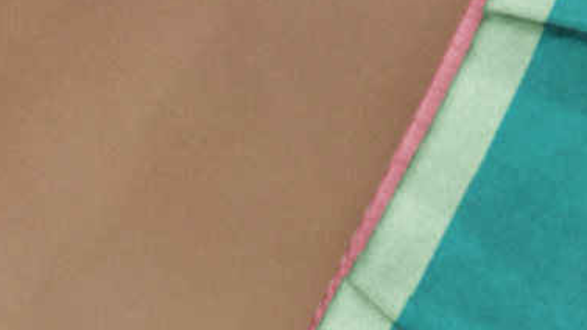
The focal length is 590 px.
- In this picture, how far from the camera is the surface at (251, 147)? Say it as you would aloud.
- Three hundred sixty-nine millimetres
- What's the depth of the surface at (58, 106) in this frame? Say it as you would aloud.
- Three hundred seventy millimetres
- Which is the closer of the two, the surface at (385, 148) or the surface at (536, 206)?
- The surface at (536, 206)
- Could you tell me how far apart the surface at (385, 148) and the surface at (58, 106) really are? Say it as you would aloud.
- Two hundred five millimetres
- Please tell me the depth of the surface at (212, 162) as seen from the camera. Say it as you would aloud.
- Three hundred sixty-seven millimetres
